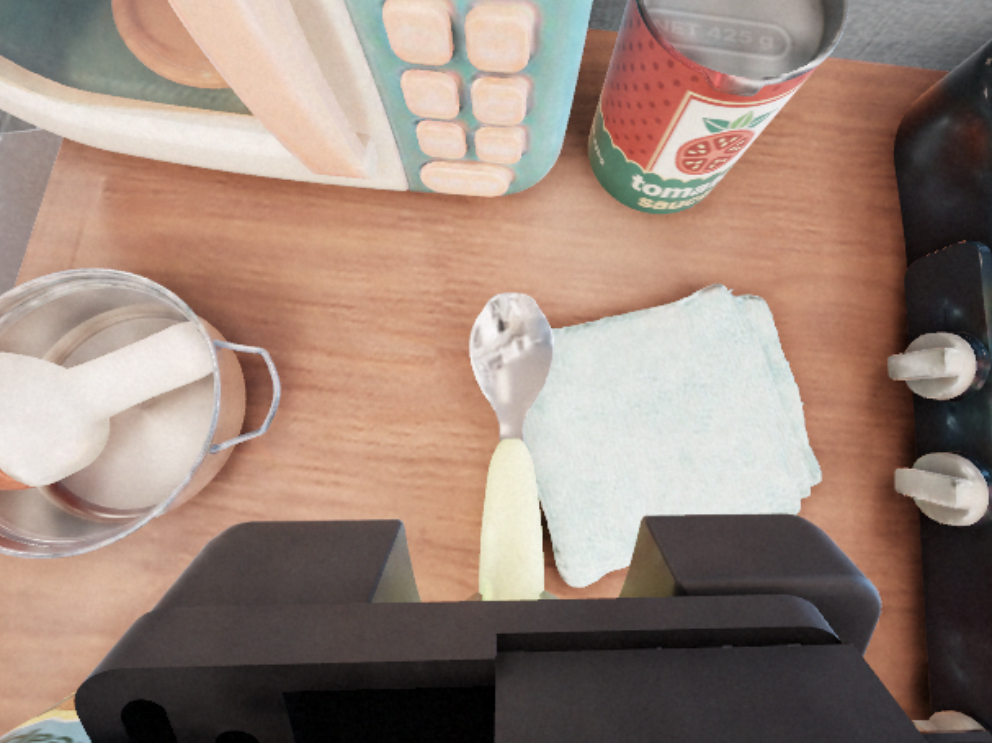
How far off is the tomato sauce can at column 687, row 61 from the fingertips in each gripper direction? Measure in cm. Positive means right and up and forward.
[5.4, 16.1, 4.3]
